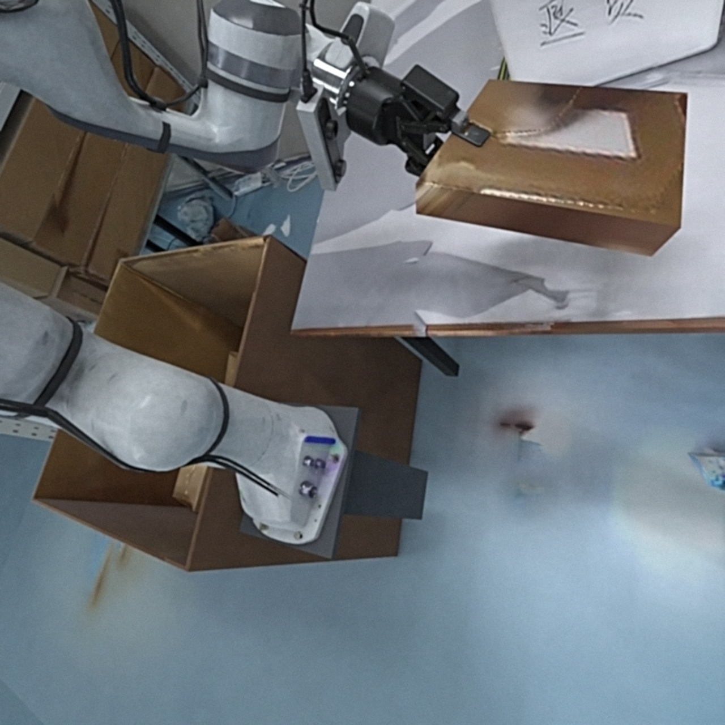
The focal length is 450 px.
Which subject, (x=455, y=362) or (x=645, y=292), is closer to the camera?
(x=645, y=292)

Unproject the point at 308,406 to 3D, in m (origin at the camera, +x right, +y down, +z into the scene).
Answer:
(-0.095, 0.079, 0.792)

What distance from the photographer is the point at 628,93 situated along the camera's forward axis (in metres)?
0.465

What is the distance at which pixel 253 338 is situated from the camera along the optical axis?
34.40 inches

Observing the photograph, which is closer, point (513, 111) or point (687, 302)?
point (513, 111)

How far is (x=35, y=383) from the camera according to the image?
0.406 meters

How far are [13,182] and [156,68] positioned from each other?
0.749m

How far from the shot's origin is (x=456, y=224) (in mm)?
769

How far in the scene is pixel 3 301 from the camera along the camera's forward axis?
0.369m

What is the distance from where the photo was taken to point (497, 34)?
86.3 cm

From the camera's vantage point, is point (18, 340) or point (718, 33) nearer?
point (18, 340)

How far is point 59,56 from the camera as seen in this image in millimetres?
352

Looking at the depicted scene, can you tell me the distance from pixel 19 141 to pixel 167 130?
4.157 ft

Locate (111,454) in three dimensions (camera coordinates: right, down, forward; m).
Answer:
(-0.241, 0.088, 0.427)

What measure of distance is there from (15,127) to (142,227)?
43.9 centimetres

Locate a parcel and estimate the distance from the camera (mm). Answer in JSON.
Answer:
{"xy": [614, 171], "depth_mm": 443}

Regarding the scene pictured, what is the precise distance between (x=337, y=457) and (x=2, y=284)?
1.608 feet

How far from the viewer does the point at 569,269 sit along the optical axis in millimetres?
643
